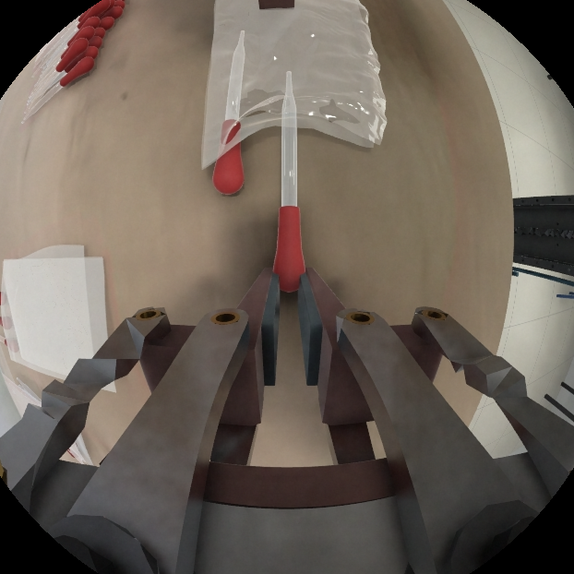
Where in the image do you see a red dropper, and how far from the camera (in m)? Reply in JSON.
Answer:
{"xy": [287, 250], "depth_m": 0.100}

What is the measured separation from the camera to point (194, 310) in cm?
12.2

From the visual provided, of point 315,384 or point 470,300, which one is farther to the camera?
point 470,300

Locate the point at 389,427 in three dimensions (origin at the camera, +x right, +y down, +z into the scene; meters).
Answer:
(0.011, 0.015, 0.020)

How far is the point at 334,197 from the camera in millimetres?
110

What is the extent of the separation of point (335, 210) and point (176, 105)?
111mm

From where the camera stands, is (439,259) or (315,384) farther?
(439,259)

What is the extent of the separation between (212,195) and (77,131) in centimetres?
13.3

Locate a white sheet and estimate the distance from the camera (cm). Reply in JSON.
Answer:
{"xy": [52, 352], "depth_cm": 10.9}

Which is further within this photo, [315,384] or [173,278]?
[173,278]

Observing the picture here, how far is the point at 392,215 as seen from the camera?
4.40 inches

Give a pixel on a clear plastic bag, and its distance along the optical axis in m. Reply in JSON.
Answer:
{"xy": [292, 44], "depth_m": 0.076}

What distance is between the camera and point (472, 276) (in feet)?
0.389

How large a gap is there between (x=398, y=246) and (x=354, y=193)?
0.037 m

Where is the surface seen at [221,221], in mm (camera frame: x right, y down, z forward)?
(-33, -33, 112)

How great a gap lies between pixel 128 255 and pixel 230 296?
0.221 ft

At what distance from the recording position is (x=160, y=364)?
44mm

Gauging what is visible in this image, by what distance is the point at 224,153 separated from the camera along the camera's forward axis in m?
0.093

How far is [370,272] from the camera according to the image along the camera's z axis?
0.387 ft

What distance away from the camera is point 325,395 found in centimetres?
4.8
